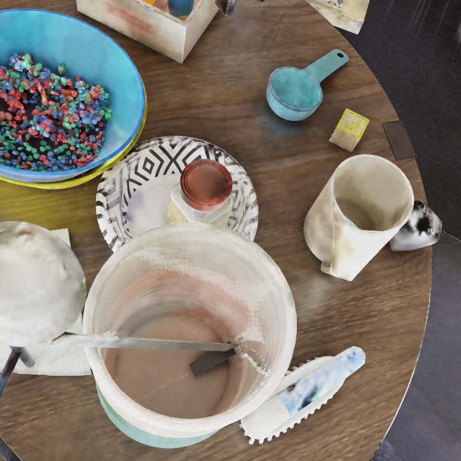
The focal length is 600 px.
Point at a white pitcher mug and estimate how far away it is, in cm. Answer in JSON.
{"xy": [368, 181], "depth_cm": 59.2}
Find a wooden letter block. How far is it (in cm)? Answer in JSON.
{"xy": [355, 127], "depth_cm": 65.0}
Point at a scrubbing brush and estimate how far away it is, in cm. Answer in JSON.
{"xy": [320, 377], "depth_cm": 49.8}
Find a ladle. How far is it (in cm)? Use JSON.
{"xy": [9, 285], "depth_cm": 27.7}
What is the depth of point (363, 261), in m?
0.530
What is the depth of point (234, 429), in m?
0.531
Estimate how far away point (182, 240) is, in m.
0.403
